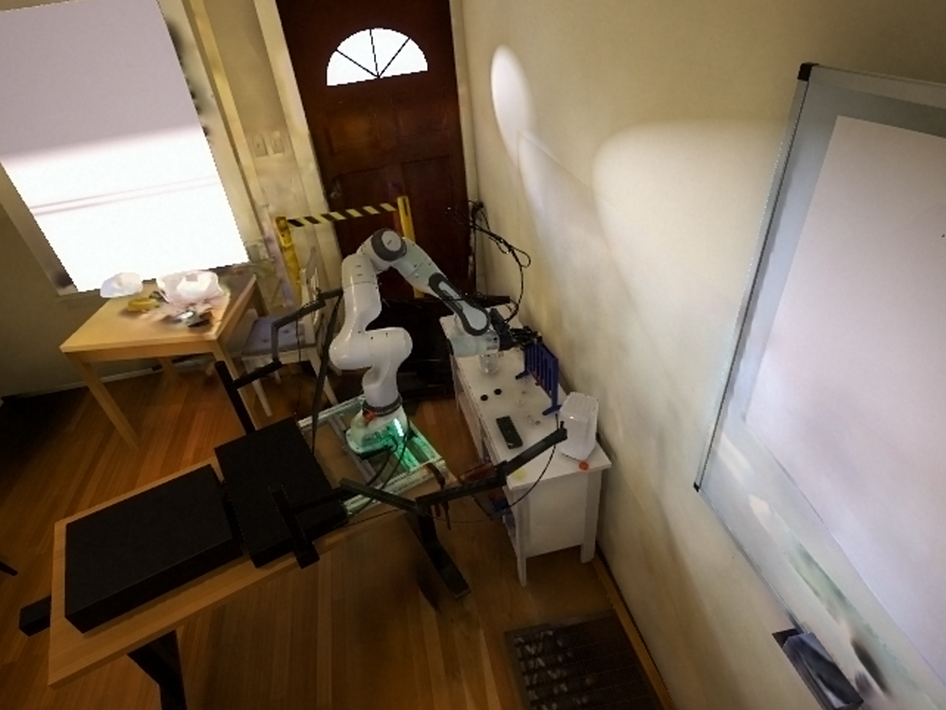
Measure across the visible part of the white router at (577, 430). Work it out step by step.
Actual span ~ 23.1 cm
Opposite edges: (575, 459), (580, 393)
Span in the image = sqrt((580 - 575)**2 + (459 - 393)**2) = 66 px
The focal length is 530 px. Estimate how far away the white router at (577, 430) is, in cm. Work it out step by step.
Depth = focal length * actual span / span in the image = 530 * 23.1 / 66 = 185.5 cm
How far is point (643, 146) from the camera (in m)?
1.256
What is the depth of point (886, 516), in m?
0.725
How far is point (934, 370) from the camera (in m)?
0.636
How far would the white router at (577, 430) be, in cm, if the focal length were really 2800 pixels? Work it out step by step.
Depth = focal length * actual span / span in the image = 2800 * 23.1 / 66 = 980.0 cm
